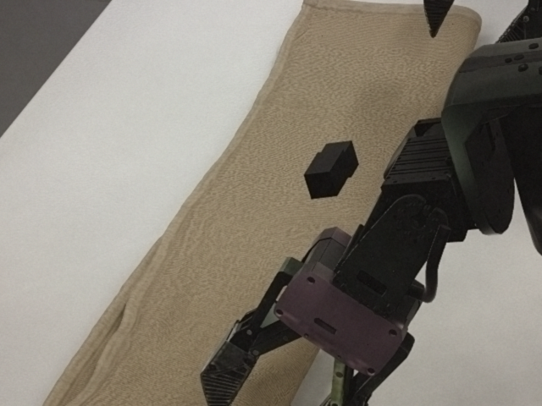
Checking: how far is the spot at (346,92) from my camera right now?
Roughly 2.15 m.
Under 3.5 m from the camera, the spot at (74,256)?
Yes.
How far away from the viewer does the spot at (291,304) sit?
Roughly 1.56 m.
